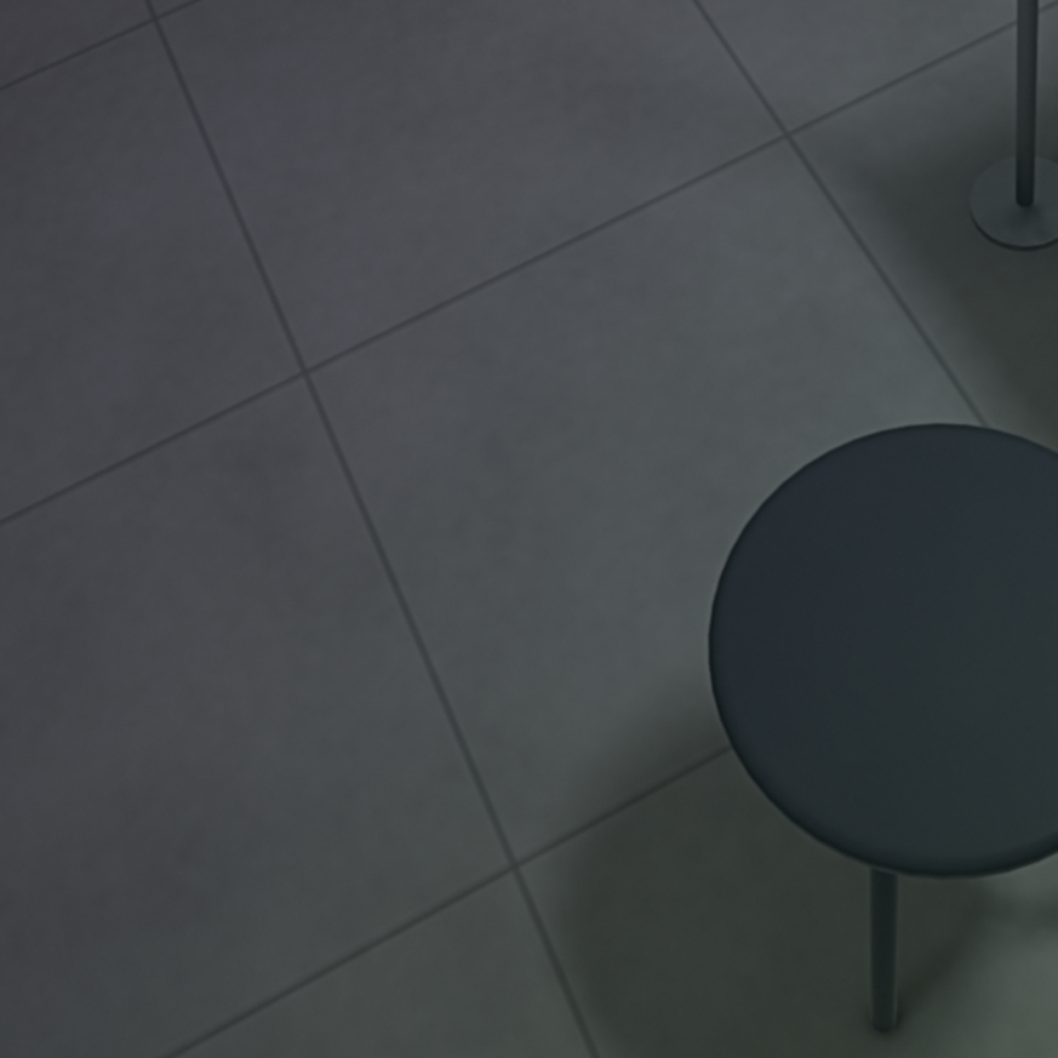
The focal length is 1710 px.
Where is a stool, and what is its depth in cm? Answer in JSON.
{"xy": [944, 634], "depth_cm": 115.7}
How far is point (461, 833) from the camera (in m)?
1.590
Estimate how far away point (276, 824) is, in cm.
161.4
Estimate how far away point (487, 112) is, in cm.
204.0
